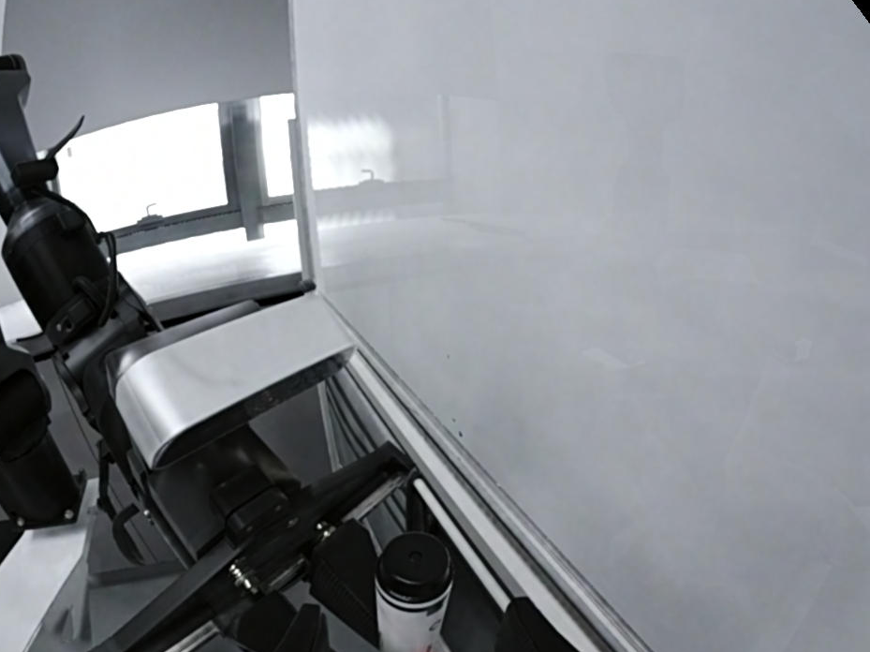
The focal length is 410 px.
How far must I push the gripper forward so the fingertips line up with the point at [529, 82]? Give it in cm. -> I'd say 8.5 cm.
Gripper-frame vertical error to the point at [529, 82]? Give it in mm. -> The gripper should go 174 mm up.
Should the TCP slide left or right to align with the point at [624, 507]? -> Going by the photo, right.
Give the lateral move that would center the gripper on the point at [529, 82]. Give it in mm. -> Roughly 53 mm right.
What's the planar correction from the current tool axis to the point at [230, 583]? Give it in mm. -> Move 66 mm left and 21 mm down.
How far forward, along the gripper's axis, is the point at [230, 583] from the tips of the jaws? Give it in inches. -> Still 1.4 in.
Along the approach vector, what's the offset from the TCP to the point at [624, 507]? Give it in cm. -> 5.7 cm more.
